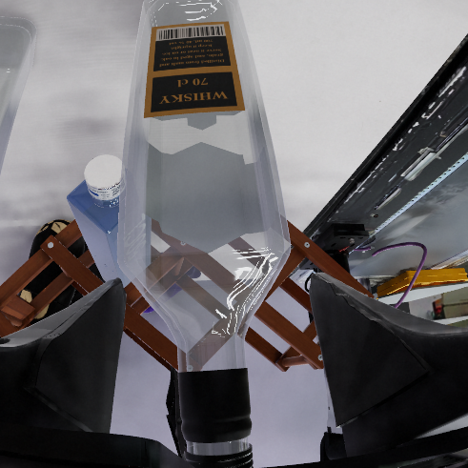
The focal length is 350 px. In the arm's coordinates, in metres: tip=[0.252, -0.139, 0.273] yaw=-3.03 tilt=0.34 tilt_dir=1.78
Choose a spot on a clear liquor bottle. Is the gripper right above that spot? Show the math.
Clear liquor bottle: pixel (180, 189)
Going straight down, the gripper lands at: (197, 18)
Offset right in the image ≈ -0.011 m
Offset up in the image ≈ 0.025 m (measured in the arm's xy plane; from this camera angle, the point appears below the landing spot)
Image right, in the arm's axes = (cos(yaw), sin(yaw)) = (cos(-3.03), sin(-3.03)) = (-0.994, -0.111)
Image up, in the arm's axes = (-sin(yaw), cos(yaw)) = (0.111, -0.994)
Move = offset right * image right + offset up * image up = -0.011 * (-0.994, -0.111) + 0.025 * (0.111, -0.994) = (0.014, -0.024) m
Goal = tip + move = (0.252, -0.139) + (0.014, -0.024) = (0.266, -0.163) m
Distance to move = sqrt(0.014^2 + (-0.024)^2) = 0.028 m
Lined up (within 0.02 m)? 0.028 >= 0.02, so no
